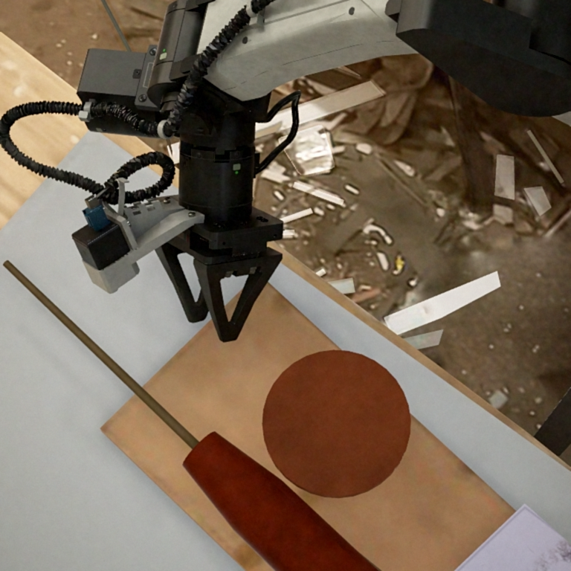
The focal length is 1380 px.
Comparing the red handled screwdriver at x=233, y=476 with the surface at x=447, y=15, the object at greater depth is the red handled screwdriver at x=233, y=476.
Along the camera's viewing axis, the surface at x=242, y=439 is 107.8 cm out.
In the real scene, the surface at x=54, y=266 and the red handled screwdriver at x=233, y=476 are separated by 24.7 cm, point to point.
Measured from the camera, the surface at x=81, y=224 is 114.8 cm away.
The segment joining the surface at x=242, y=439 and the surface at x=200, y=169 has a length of 21.5 cm.
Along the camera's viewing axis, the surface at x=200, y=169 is 102.7 cm out.
